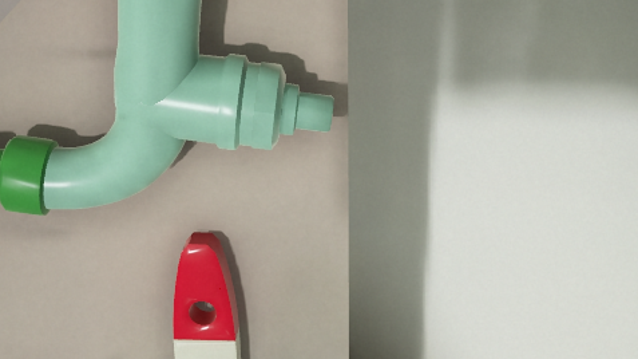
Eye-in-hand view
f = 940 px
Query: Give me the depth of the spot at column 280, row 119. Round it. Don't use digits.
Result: Twenty-three centimetres.
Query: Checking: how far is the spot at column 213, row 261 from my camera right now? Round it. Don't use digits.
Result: Twenty-six centimetres.
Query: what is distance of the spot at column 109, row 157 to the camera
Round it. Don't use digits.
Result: Twenty-four centimetres.
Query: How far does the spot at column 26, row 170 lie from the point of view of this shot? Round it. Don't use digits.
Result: Twenty-four centimetres.
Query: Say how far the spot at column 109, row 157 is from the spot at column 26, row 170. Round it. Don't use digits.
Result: Two centimetres.
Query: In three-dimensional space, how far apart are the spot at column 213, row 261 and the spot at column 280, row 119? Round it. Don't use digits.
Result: Five centimetres.
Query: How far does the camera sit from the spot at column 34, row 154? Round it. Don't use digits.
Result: Twenty-four centimetres.
